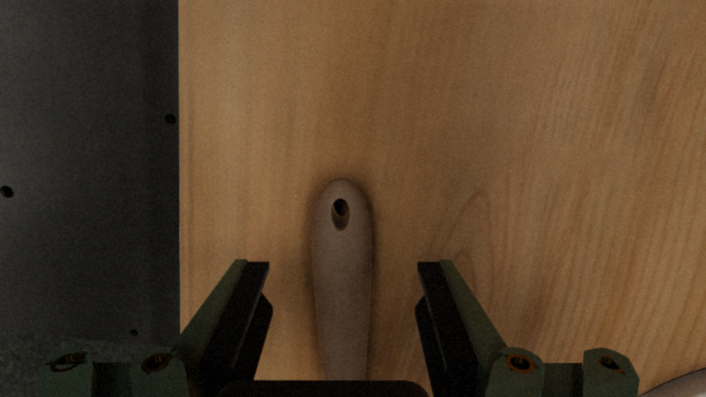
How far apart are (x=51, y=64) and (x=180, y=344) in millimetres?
396

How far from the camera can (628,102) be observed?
16.6cm

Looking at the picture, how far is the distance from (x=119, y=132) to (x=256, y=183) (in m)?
0.30

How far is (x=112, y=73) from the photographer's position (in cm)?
39.1

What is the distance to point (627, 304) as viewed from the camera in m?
0.20

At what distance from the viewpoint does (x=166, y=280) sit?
46.4 centimetres

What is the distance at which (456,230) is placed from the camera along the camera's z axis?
18.5cm

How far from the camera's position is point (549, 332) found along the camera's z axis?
20.3 cm

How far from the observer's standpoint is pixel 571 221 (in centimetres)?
18.4

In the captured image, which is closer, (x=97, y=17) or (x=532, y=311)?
(x=532, y=311)

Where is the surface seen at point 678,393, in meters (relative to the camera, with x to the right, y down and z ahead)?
(0.157, 0.094, 0.206)

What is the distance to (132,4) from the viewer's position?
14.64 inches

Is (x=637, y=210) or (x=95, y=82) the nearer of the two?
(x=637, y=210)

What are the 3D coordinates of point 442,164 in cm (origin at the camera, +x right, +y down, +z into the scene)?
(3.7, -1.4, 17.5)

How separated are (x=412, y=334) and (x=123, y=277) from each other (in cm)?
37.9

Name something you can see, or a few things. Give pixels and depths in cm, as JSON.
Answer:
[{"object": "brown slotted skimmer spoon", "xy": [349, 334], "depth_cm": 18.1}]

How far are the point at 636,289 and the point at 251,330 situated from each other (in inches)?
6.77
